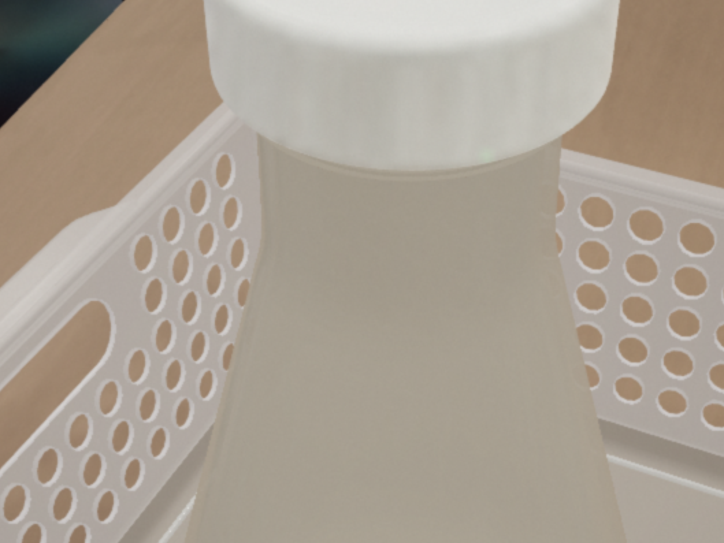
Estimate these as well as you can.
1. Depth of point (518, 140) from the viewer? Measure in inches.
6.8
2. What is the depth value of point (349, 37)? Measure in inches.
6.4
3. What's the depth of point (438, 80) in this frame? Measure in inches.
6.5
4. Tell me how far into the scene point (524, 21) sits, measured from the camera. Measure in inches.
6.5
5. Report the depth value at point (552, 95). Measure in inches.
6.8
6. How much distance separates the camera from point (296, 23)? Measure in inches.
6.5
